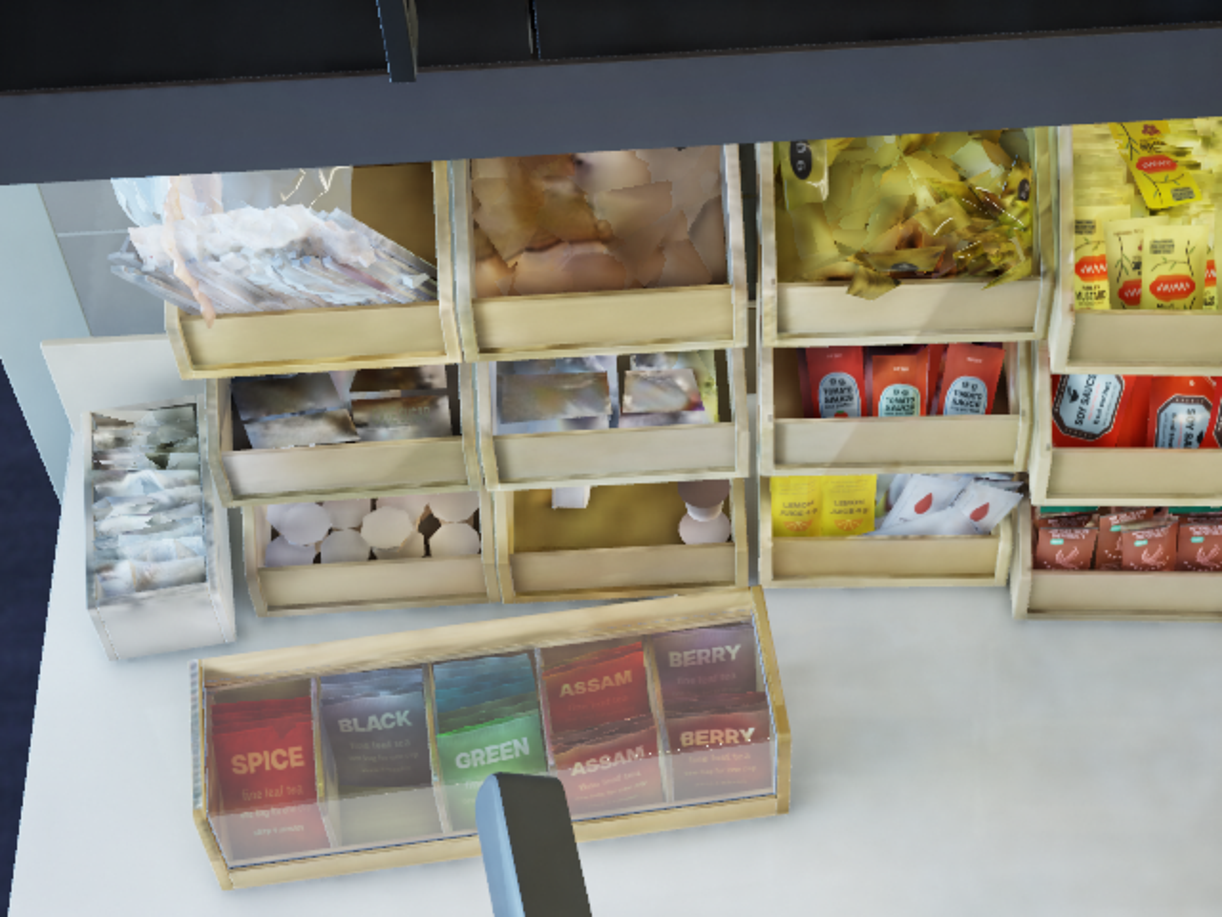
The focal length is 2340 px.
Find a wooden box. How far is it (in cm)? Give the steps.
Pixel: (558, 694)
Endpoints: (191, 777), (784, 697)
Span in the image = √((784 − 191)² + (777 − 697)²) = 598 px
Physical span ≈ 35.9 cm
Depth = focal length × physical span ÷ span in the image = 2340 × 35.9 ÷ 598 = 140.5 cm
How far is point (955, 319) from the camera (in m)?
1.348
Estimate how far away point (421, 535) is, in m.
1.574
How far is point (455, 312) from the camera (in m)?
1.341
